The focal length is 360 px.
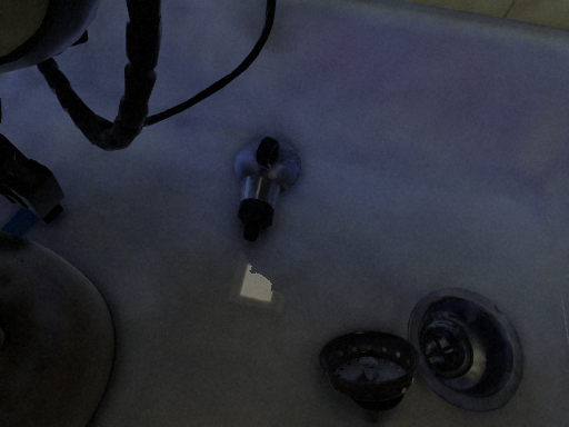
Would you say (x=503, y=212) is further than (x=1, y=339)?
Yes

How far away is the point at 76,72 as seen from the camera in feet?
1.39

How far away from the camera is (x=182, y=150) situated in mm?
423

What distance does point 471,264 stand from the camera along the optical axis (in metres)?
0.39

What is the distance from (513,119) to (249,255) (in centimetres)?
29.9

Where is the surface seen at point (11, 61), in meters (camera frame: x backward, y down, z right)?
(-0.127, -0.053, -0.095)

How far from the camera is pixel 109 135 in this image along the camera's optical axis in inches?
6.34

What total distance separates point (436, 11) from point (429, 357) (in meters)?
0.33

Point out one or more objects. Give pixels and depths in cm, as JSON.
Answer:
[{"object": "small silver black cap", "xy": [256, 220], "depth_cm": 35.9}, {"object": "sink strainer", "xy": [345, 363], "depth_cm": 32.5}]

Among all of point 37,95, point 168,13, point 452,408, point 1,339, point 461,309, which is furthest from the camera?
point 37,95

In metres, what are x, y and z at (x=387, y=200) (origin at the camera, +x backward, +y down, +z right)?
(-0.412, -0.014, 0.116)

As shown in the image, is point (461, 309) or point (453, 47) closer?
point (453, 47)

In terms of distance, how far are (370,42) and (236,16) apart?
0.413 feet

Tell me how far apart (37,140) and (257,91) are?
10.11 inches

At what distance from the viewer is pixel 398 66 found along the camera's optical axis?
0.34m

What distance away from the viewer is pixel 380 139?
0.42 metres

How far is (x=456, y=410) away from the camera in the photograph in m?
0.32

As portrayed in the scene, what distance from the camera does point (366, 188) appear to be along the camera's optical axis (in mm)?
418
